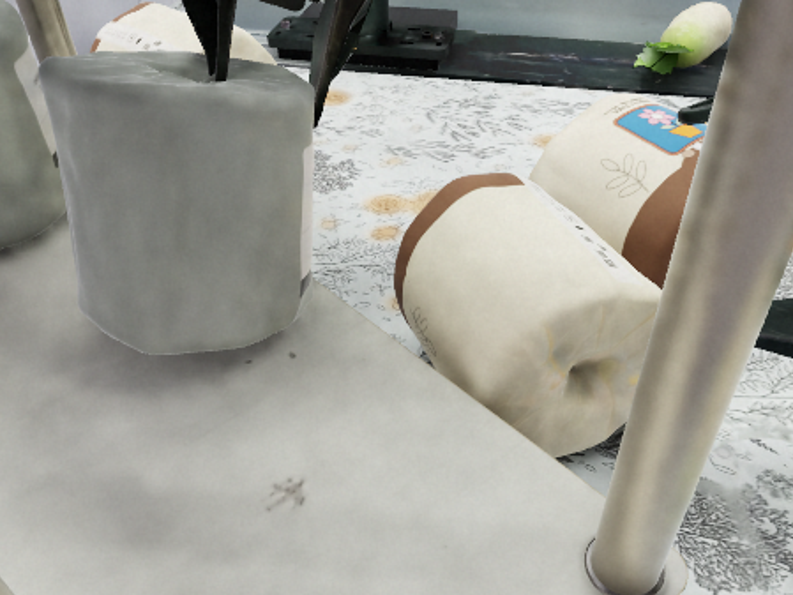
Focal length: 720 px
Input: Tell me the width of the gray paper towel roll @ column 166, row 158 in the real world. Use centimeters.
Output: 10.1 centimetres
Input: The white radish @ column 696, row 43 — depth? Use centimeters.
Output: 73.2 centimetres
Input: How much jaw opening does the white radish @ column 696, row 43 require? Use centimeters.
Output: 4.8 centimetres
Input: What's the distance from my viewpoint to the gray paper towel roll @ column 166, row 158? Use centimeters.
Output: 26.6 centimetres
